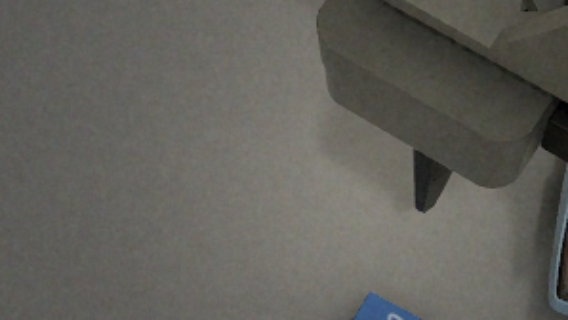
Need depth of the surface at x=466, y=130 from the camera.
184 mm.

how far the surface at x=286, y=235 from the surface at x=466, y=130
253 mm.

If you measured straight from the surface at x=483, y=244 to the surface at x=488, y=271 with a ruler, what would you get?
14 mm.

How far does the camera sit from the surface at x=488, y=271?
444 mm.

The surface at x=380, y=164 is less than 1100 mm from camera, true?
Yes.

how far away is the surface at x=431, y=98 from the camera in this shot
186 mm.

